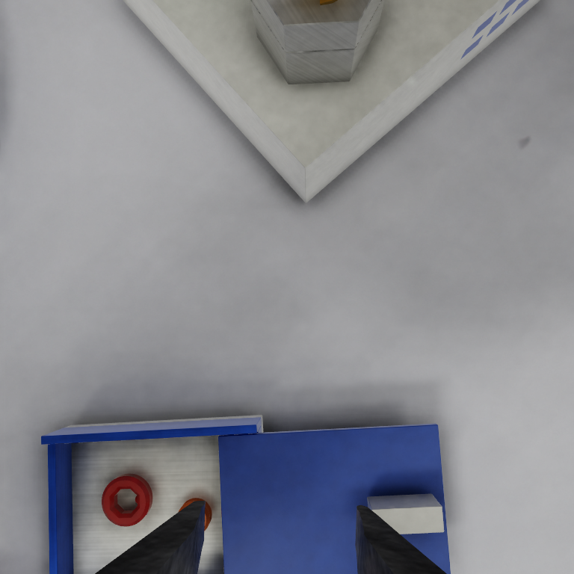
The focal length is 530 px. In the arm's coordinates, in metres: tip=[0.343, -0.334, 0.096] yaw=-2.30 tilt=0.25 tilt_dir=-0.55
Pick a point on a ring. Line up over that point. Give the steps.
Ring: at (110, 507)
Where the gripper would land: (289, 467)
Gap right in the picture ≈ -0.065 m
Gap up in the picture ≈ -0.020 m
Picture right, in the arm's axes = (cos(yaw), sin(yaw)) = (cos(-2.30), sin(-2.30)) = (-0.666, -0.746)
Picture up, in the arm's axes = (-sin(yaw), cos(yaw)) = (0.746, -0.666)
Move = gap right · picture right + gap up · picture up = -0.065 · (-0.666, -0.746) + (-0.020) · (0.746, -0.666) = (0.028, 0.062) m
Target = tip + move = (0.343, -0.334) + (0.028, 0.062) = (0.371, -0.272) m
Distance to move = √(0.028² + 0.062²) = 0.068 m
Already lined up (within 0.02 m)? 0.068 ≥ 0.02, so no
